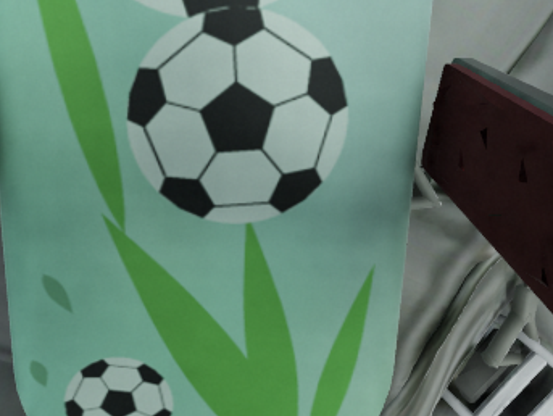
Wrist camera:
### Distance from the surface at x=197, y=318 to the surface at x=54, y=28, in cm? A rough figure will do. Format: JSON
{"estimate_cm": 6}

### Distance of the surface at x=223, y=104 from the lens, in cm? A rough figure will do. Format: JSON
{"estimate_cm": 7}

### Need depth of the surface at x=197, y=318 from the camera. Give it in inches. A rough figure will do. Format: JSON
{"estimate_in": 3}

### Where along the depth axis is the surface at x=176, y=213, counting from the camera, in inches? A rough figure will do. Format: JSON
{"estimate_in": 3}

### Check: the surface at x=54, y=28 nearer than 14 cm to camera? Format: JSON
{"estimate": true}

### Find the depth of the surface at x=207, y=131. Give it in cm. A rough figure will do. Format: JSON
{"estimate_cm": 7}

